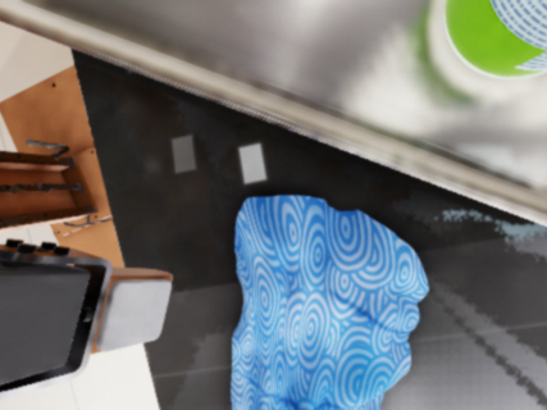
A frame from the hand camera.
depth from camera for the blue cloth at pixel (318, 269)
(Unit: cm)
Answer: 16.5 cm
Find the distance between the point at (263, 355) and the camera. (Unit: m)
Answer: 0.174 m
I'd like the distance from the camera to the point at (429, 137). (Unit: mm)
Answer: 170 mm
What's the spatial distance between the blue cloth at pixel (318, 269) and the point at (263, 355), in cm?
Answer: 6.6 cm
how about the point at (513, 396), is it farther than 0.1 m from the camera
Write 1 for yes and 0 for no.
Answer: 1
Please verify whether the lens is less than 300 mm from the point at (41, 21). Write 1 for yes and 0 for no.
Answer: 1
